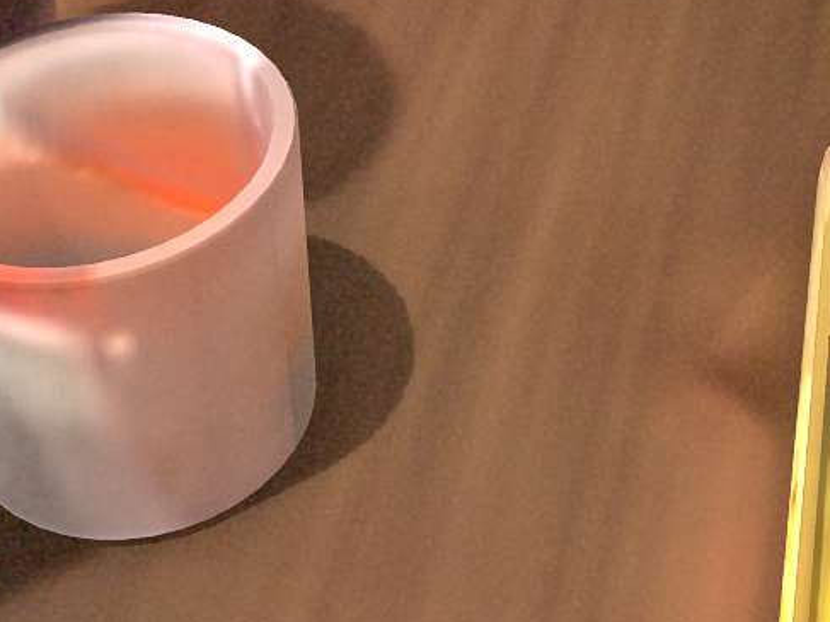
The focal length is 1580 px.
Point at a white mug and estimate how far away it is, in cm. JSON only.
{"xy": [157, 382], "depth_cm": 23.2}
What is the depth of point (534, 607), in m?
0.244
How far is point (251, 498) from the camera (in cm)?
26.4
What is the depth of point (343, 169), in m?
0.322
